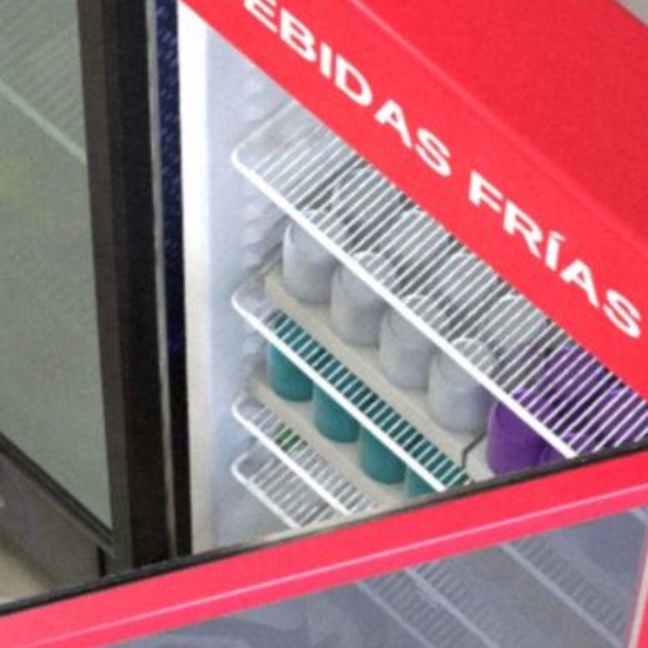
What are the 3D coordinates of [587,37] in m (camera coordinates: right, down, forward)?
(0.209, -0.227, 3.303)

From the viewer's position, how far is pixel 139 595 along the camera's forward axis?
334.8 centimetres

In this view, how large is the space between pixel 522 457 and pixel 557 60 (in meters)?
0.72

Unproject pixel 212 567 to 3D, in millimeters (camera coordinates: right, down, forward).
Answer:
(-90, 196, 3361)

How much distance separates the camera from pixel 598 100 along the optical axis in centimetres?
327.5

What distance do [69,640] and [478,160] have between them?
1.655ft

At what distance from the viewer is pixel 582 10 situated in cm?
331.5

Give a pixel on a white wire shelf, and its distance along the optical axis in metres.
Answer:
(275, 507), 4.419 metres

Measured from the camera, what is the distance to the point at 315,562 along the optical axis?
3365mm

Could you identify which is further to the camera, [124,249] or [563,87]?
[124,249]

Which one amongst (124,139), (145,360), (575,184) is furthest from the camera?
(145,360)

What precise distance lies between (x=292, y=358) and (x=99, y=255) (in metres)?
0.24

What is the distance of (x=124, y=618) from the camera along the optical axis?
131.41 inches

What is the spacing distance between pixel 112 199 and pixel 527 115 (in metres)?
0.88

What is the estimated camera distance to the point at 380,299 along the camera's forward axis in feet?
13.06

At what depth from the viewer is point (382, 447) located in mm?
4173

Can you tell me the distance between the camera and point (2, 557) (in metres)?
5.27

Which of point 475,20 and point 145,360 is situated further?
point 145,360
